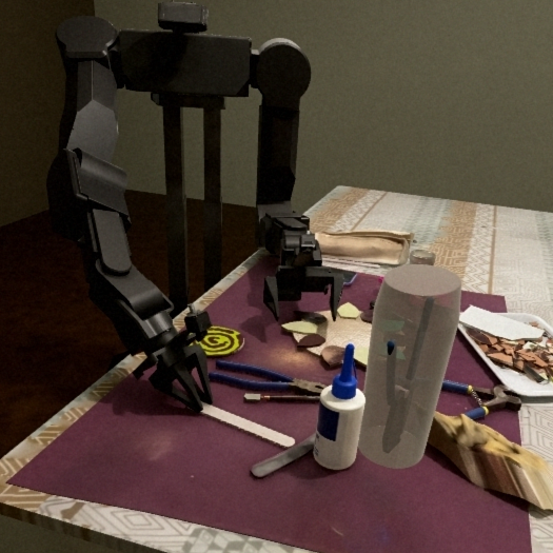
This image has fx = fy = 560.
> Where along the depth axis is the crumpled rag @ (469, 448), counting from the camera (cm)?
About 69.2 cm from the camera.
> Where along the depth axis is the white nail file @ (290, 441), counting from the camera (cm)?
About 73.9 cm from the camera.
> Where along the depth axis is the purple work mat @ (173, 441), counting from the camera (cm)?
About 73.8 cm from the camera.
> Where along the depth axis is the tall translucent container @ (393, 435), counting from the camera (cm)?
About 68.2 cm from the camera.
> Where along the depth axis is the spot at pixel (521, 318), counting from the camera (cm)?
About 113.1 cm from the camera.
> Where along the depth axis is the spot at pixel (279, 222), counting from the camera (cm)?
About 122.9 cm from the camera.
> is the white glue bottle @ (333, 455) closer than 30 cm to the camera
no
> Say the depth of the spot at pixel (57, 406). (Unit: cm)
About 202.8 cm from the camera.
